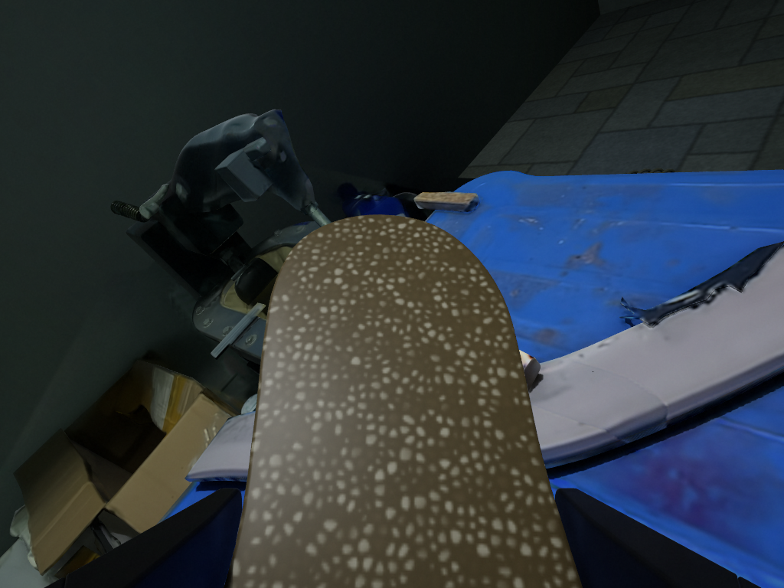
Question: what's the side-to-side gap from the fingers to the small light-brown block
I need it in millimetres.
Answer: right by 55mm

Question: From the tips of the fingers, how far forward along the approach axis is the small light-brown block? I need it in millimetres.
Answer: roughly 247mm

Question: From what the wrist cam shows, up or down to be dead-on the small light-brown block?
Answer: up

